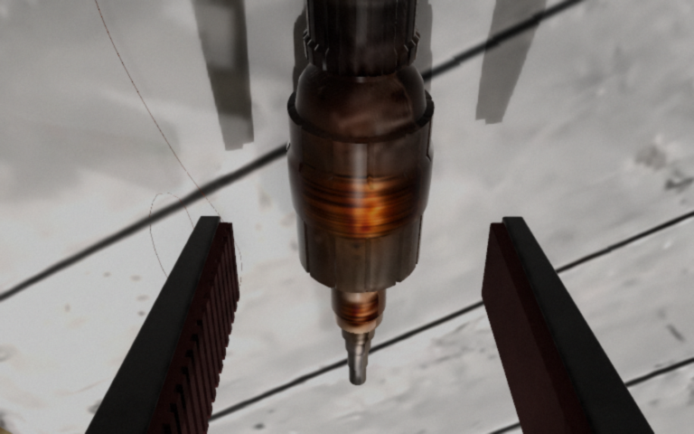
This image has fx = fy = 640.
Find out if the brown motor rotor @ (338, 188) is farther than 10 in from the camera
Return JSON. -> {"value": false}
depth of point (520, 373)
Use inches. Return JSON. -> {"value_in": 4.8}
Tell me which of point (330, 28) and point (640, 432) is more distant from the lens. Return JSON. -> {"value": "point (330, 28)"}
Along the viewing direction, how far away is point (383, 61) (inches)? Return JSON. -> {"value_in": 5.1}
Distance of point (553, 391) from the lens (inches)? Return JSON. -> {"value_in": 4.0}
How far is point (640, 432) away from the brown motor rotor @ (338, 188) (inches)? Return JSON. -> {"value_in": 3.0}
